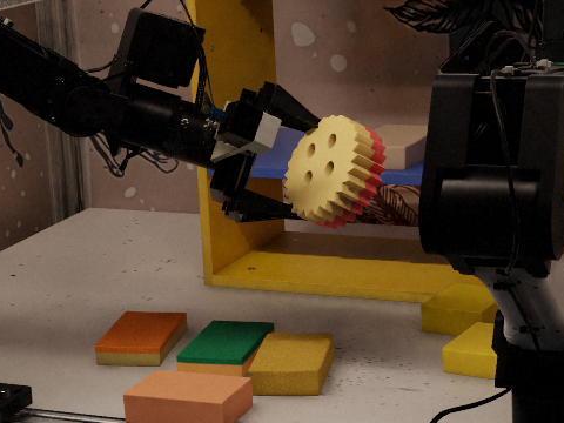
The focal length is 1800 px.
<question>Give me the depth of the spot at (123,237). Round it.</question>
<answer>2.3 m</answer>
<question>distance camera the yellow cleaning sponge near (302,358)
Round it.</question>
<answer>1.7 m</answer>
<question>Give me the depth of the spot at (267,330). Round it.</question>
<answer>1.8 m</answer>
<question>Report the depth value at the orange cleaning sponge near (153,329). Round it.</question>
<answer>1.9 m</answer>
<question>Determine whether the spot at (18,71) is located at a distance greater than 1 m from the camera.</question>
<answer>yes</answer>
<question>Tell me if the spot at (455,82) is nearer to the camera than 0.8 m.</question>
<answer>no</answer>
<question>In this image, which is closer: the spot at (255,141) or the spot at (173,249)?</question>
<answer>the spot at (255,141)</answer>
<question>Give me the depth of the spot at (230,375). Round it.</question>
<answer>1.8 m</answer>
